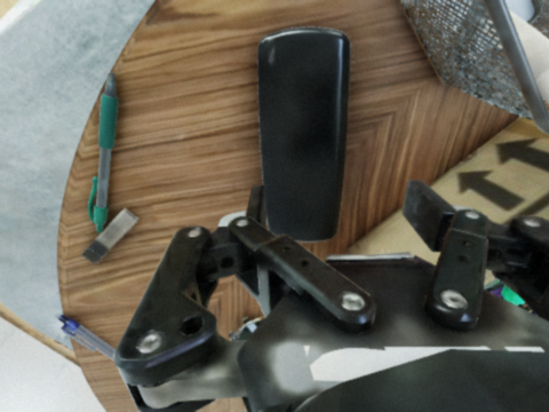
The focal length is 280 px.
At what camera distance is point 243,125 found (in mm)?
226

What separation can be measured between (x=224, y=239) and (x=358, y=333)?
0.210ft

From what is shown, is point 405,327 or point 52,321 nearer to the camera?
point 405,327

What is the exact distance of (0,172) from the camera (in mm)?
776

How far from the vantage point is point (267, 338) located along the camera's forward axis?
7.1 centimetres

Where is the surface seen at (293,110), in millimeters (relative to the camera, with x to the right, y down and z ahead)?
(13, -65, 192)

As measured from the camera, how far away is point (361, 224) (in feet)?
0.88

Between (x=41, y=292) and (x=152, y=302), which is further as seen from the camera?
(x=41, y=292)

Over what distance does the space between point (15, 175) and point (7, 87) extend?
0.23m

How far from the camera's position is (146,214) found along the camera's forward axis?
0.863ft

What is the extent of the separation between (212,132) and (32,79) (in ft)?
2.37

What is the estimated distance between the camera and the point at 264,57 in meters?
0.19

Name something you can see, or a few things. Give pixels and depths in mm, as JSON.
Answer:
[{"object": "black glasses case", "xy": [292, 87], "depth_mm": 187}, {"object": "green pen", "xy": [103, 140], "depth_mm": 221}, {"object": "mesh container", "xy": [431, 16], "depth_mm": 153}]

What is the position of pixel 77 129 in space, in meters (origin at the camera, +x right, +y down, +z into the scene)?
(-0.493, -0.190, 0.713)

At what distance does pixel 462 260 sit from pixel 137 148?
0.771 feet

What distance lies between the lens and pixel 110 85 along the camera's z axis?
0.675 feet

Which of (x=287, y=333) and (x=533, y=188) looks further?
(x=533, y=188)

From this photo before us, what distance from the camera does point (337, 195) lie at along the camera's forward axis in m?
0.22
